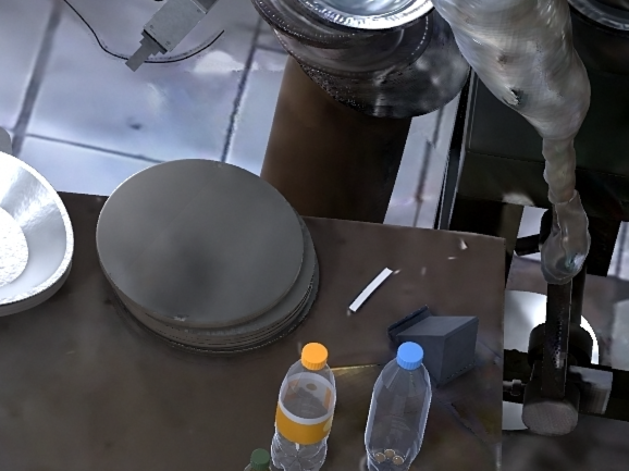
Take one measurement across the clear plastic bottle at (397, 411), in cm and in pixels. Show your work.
True size ~ 6.6 cm
Edge pixels: (370, 406), (427, 417)
Size in pixels = sqrt((427 - 370)**2 + (417 - 406)**2) = 58 px
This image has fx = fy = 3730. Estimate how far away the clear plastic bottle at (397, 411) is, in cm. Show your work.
Depth = focal length * true size / size in pixels = 3730 * 6.6 / 58 = 424.4 cm
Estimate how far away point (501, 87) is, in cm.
440.1
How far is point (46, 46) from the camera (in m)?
5.79
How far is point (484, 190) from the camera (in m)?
4.75
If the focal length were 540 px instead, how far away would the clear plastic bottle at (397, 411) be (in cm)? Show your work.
Depth = focal length * true size / size in pixels = 540 * 6.6 / 58 = 61.4 cm
